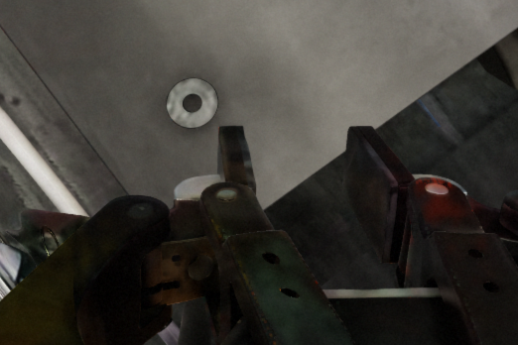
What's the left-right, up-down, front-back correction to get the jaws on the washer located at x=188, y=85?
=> 0.030 metres to the left, 0.001 metres up, 0.063 metres forward
